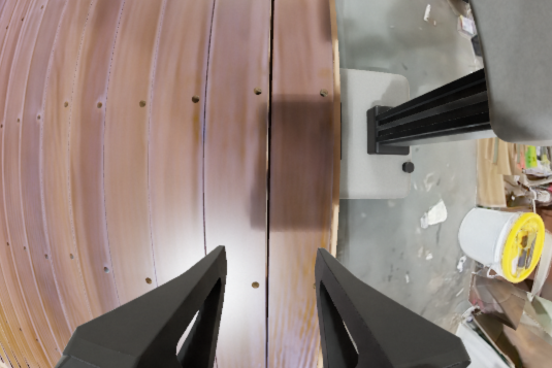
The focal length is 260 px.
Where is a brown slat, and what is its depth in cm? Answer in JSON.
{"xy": [298, 23], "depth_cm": 15.5}
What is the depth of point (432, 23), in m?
1.012
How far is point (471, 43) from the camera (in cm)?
101.4
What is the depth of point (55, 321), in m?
0.168
